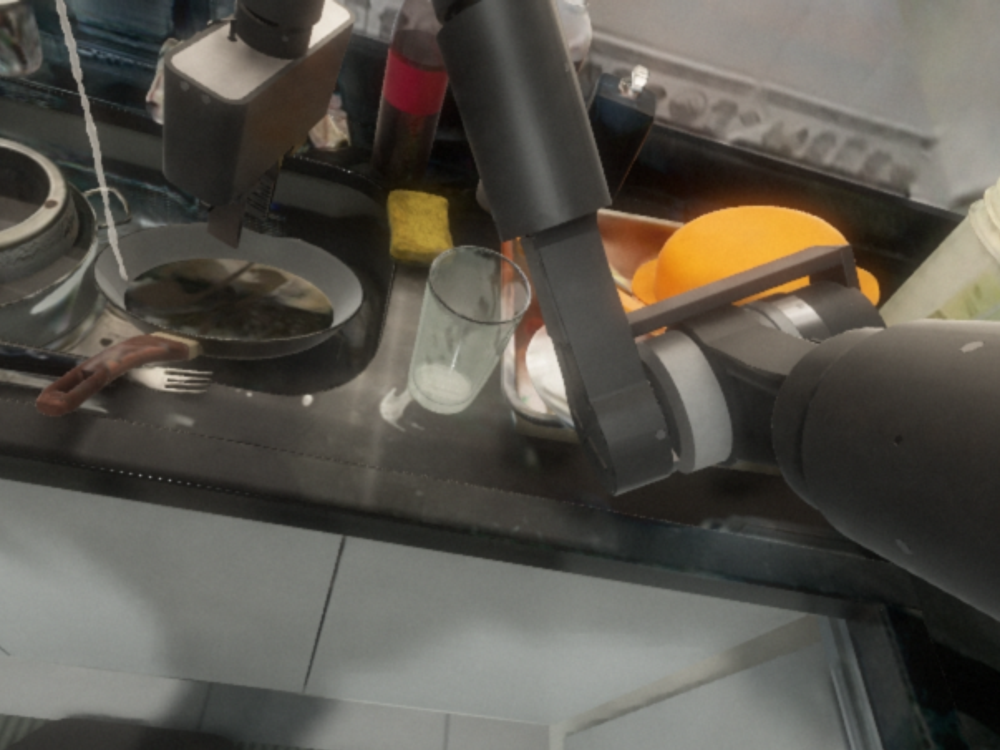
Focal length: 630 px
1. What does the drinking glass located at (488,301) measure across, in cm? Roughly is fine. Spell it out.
seven centimetres
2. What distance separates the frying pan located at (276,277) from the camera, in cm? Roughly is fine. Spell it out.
seventy-seven centimetres
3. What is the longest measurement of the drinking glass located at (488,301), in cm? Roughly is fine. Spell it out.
fourteen centimetres
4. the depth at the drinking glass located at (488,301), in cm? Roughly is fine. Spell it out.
fifty-one centimetres
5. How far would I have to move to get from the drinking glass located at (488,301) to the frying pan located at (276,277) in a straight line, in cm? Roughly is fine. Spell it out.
thirty-seven centimetres
